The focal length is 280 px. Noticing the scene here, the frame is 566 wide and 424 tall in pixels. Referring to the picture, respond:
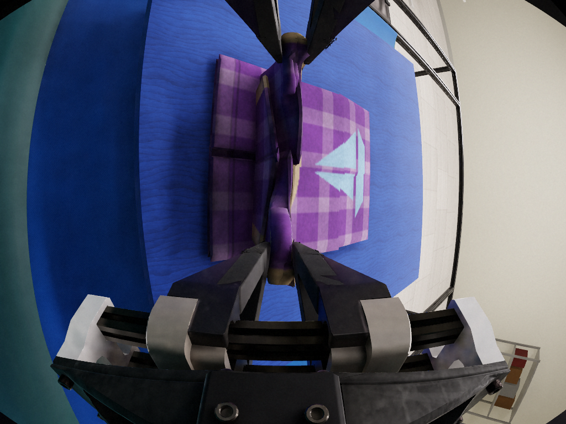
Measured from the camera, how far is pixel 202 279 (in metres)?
0.092

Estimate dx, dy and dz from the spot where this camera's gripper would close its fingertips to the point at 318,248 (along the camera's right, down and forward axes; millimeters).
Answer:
(35, 16, 93)

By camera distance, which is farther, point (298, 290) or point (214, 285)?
point (298, 290)

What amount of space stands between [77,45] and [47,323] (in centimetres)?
28.1

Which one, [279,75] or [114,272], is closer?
[279,75]

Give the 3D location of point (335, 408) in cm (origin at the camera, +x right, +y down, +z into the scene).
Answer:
(1.0, 3.7, 4.1)

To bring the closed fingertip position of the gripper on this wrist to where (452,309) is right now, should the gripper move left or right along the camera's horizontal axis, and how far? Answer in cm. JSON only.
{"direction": "right", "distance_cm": 6.4}

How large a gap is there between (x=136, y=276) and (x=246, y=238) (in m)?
0.137

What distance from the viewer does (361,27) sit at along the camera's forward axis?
328 mm

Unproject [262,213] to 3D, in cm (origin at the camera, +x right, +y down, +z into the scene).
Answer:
(-1.5, 0.1, 19.4)

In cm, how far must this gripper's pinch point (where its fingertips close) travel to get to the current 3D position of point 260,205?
4.7

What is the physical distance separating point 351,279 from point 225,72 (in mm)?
180

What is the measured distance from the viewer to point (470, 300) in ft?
0.273

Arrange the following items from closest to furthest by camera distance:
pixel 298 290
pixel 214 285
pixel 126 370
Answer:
pixel 126 370
pixel 214 285
pixel 298 290

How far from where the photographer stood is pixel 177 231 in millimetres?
188

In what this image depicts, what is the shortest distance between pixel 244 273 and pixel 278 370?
42 millimetres

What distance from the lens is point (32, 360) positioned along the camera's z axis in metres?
0.161

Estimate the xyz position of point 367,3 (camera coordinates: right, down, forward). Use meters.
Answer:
(0.037, -0.092, 0.092)

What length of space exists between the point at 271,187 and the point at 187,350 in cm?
12.8

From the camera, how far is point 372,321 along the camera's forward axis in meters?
0.072

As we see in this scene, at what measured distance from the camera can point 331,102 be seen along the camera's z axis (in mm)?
249

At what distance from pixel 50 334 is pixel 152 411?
0.867 ft

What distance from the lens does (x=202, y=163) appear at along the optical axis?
0.648ft

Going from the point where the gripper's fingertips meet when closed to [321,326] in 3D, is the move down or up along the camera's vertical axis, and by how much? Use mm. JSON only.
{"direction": "down", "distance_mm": 18}

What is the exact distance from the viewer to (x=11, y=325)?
146mm

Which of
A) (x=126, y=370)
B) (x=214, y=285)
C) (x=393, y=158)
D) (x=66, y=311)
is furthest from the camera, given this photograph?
(x=393, y=158)

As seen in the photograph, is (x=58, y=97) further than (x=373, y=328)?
Yes
